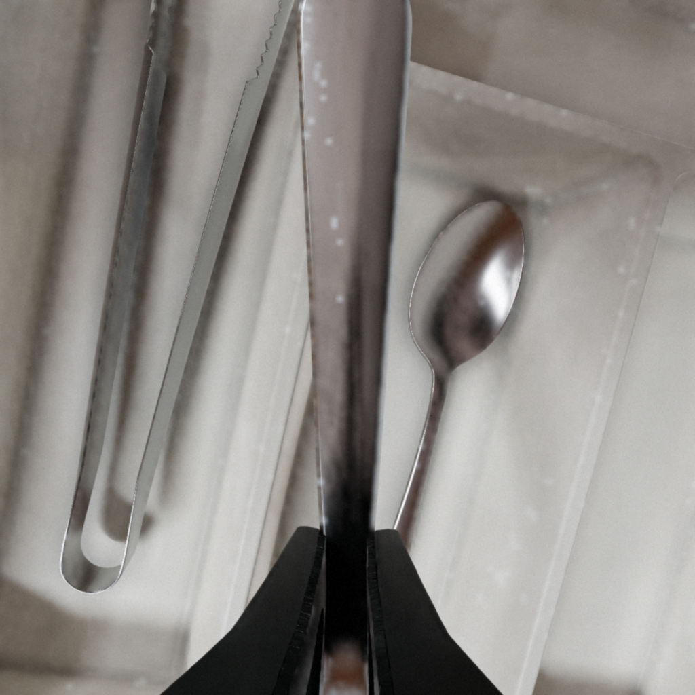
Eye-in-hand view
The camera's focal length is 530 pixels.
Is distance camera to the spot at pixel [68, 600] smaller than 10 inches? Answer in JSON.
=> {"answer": true}
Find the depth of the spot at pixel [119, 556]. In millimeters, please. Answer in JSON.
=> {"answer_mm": 203}
